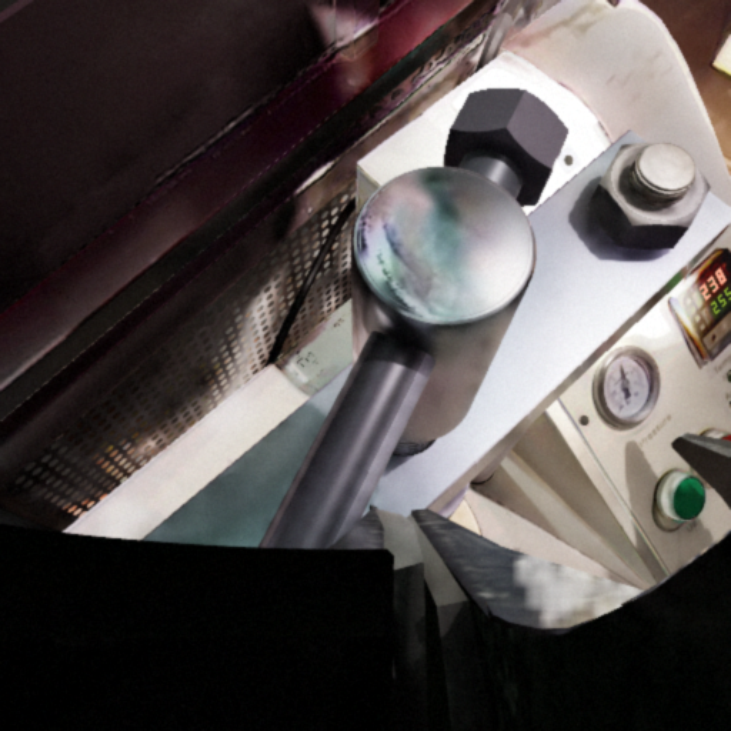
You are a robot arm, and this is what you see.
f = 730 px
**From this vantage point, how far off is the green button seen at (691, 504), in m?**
About 0.418 m.

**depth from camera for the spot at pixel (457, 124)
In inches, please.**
Approximately 4.4 in.

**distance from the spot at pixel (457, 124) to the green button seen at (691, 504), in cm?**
Roughly 37.1 cm.

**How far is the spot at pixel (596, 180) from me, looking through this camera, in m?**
I'd estimate 0.206 m.

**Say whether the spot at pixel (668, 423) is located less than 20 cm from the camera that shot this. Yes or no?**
no

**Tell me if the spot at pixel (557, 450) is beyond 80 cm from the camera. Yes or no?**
no

